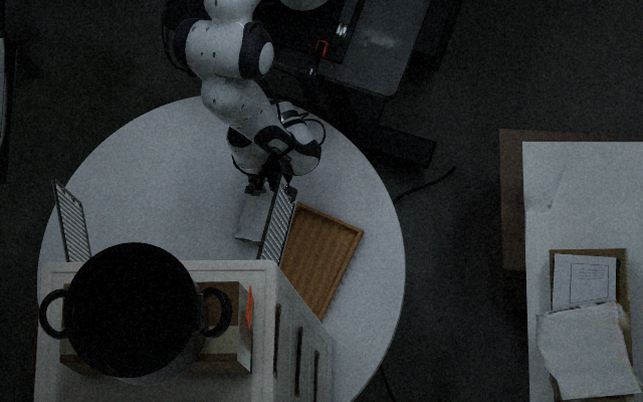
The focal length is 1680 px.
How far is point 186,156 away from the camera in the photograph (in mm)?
4191

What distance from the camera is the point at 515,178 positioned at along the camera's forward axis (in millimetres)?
4365

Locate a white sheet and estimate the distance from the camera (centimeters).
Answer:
[571, 291], 387.6 centimeters

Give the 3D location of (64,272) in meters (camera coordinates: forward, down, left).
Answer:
(3.299, 0.141, 0.503)

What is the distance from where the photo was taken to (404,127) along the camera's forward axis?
16.114ft

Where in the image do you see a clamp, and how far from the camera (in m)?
(320, 47), 3.905 m

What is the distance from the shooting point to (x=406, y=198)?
485.7cm

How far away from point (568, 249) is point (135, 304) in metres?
1.221

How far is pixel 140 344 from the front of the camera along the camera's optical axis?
10.100 feet

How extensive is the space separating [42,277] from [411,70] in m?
1.915

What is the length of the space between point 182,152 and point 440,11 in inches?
38.08

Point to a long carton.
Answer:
(619, 256)

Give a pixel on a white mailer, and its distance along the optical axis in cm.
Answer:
(577, 342), 383.5 cm

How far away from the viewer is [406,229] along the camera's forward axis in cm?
483.5

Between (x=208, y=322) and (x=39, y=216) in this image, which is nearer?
(x=208, y=322)

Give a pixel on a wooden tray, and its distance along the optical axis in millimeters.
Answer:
(322, 313), 4019 millimeters

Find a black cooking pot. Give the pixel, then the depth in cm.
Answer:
(150, 280), 310.6 cm

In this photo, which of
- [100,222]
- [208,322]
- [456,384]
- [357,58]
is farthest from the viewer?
[456,384]

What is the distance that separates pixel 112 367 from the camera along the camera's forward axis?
121.06 inches

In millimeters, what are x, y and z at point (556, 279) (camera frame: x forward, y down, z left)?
(3887, 182, -542)

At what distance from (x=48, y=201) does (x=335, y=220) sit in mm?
1260

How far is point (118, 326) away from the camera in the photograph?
3093mm
